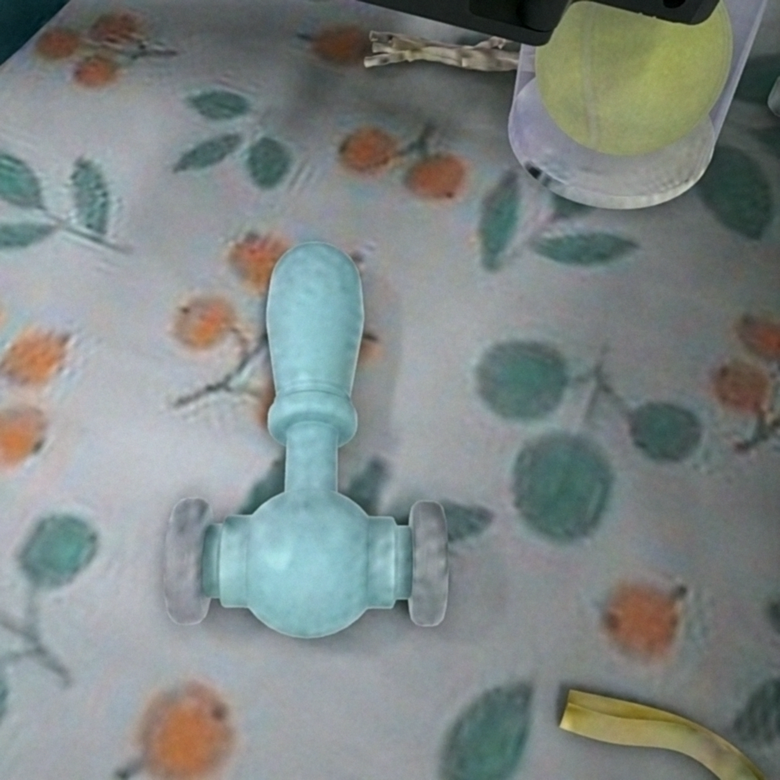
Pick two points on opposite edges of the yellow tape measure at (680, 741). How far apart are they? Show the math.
True span ≈ 4.8 cm
Edge pixels: (566, 704), (754, 765)
Span in the image = √((754 − 566)² + (765 − 704)²) = 198 px
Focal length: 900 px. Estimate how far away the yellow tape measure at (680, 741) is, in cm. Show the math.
Depth = focal length × true span ÷ span in the image = 900 × 4.8 ÷ 198 = 21.8 cm
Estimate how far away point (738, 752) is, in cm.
22.5
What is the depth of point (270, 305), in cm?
27.4
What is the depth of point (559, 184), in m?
0.327
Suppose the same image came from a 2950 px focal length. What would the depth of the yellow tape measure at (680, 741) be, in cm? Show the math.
Depth = focal length × true span ÷ span in the image = 2950 × 4.8 ÷ 198 = 71.5 cm
